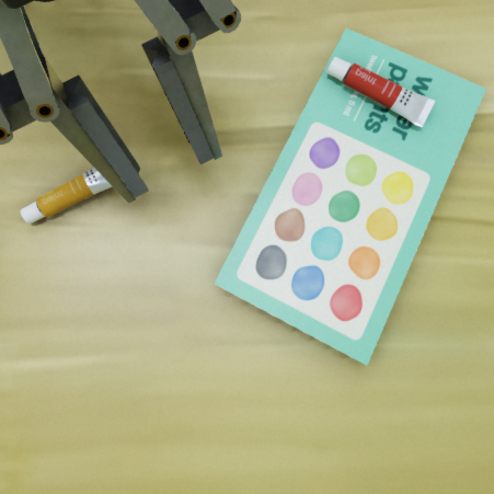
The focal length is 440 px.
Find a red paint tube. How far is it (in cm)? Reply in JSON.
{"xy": [358, 80], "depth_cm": 25.7}
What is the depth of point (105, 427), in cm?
25.2
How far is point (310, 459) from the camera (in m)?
0.24
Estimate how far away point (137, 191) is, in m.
0.21
